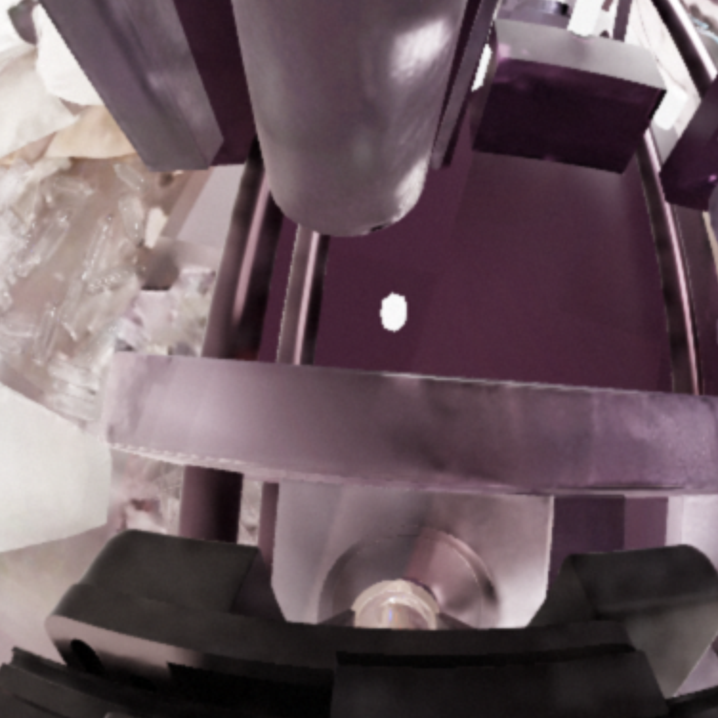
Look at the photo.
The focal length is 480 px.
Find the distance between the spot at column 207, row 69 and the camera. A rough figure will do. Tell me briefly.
Estimated at 24 cm.
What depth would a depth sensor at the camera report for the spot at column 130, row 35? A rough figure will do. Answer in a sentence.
It's about 18 cm away.
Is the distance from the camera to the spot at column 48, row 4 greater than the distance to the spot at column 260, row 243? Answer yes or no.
no
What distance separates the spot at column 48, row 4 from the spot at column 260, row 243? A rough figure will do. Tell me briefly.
Estimated: 19 cm.
